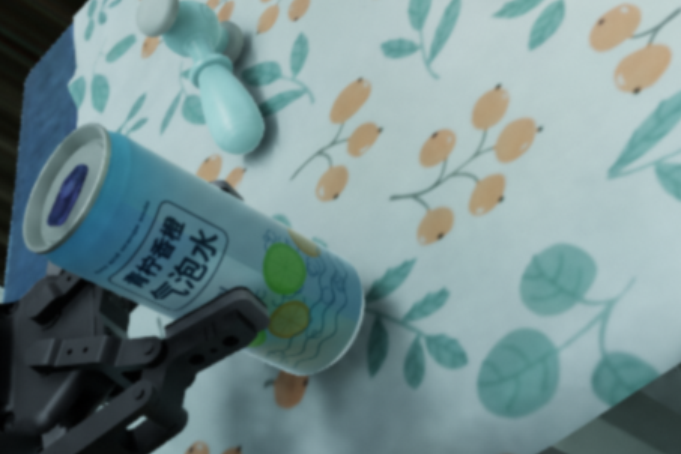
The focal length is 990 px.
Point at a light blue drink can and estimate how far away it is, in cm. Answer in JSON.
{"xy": [98, 173], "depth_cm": 36.9}
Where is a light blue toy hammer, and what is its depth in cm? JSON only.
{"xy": [193, 18], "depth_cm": 62.9}
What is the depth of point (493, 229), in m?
0.42
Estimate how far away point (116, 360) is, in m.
0.40
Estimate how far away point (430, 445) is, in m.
0.39
